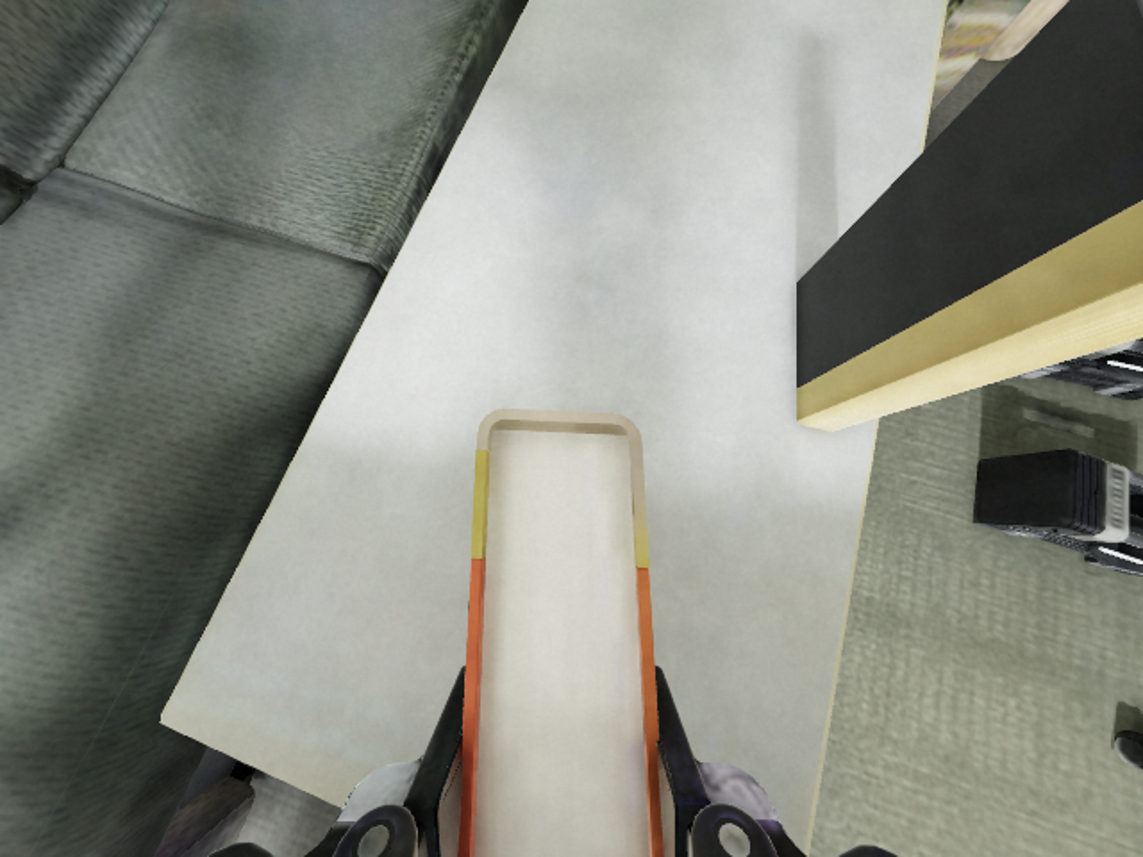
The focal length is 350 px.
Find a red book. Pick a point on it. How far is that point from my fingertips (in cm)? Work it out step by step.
Where the fingertips would meet: pixel (562, 689), depth: about 10.1 cm
Red book: pixel (556, 577), depth: about 8.5 cm
Forward = object depth - fingertip depth = 8.5 - 10.1 = -1.6 cm
Right of the fingertips: about -0.1 cm
Down from the fingertips: about -3.9 cm
Total distance = sqrt(forward^2 + right^2 + down^2) = sqrt((-1.6)^2 + (-0.1)^2 + (-3.9)^2) = 4.2 cm
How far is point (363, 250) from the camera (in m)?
0.504
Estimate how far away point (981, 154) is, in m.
0.208
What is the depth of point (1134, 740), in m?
0.636
